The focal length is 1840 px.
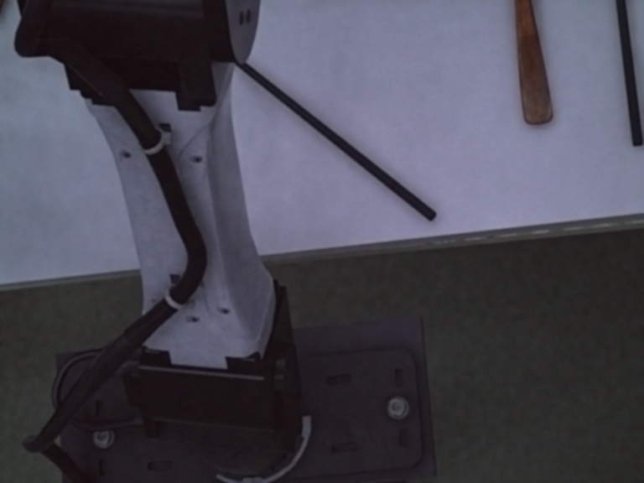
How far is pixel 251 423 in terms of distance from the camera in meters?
0.962

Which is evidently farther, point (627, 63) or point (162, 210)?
point (627, 63)

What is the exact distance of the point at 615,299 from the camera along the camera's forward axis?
1.702 metres

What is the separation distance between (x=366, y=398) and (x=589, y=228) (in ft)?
0.556

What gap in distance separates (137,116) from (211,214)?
83mm

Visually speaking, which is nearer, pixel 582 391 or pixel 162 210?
pixel 162 210

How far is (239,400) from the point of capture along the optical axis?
3.107 ft

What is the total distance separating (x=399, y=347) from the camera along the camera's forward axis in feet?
3.553

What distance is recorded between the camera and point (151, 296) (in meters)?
0.906

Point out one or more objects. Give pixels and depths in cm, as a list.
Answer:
- dark chopstick [634,123]: 108.0 cm
- brown wooden spoon [541,95]: 109.4 cm

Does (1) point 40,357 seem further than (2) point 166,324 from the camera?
Yes

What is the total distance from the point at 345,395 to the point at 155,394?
0.505ft

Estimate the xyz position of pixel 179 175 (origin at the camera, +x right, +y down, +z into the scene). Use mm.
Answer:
(-65, -30, 833)

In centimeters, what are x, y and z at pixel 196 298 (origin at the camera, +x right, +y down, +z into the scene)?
(-6.1, 2.8, 89.7)

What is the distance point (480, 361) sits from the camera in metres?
1.714

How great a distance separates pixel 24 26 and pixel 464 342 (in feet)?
3.477

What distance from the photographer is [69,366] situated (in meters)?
1.080

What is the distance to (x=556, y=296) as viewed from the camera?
5.618 ft
